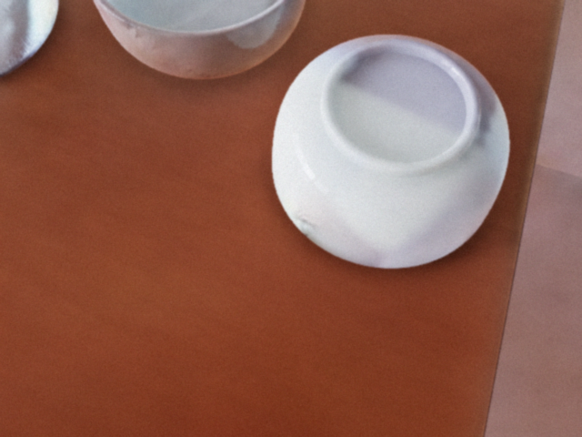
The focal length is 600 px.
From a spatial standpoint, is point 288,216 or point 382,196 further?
point 288,216

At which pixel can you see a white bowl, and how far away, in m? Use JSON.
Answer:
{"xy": [375, 174], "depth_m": 0.249}

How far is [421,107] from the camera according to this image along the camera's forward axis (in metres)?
0.261

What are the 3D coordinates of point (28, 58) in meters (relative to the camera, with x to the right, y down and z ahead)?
(-0.147, -0.089, 0.335)

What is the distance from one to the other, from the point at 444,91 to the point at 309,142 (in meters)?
0.065

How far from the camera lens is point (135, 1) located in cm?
33.6

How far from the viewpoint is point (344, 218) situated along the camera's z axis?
10.09 inches

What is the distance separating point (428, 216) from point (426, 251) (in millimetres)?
26

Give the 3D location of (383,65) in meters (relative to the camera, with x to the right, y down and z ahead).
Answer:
(0.042, -0.069, 0.271)

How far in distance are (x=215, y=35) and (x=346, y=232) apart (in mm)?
108

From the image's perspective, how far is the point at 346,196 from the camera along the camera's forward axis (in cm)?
25.1

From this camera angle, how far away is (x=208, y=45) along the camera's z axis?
278 millimetres

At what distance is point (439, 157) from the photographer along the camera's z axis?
246 millimetres

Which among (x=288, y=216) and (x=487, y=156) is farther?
(x=288, y=216)

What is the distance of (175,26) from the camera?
0.334m

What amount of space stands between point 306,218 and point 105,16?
138mm

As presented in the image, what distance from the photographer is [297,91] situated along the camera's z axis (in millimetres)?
273
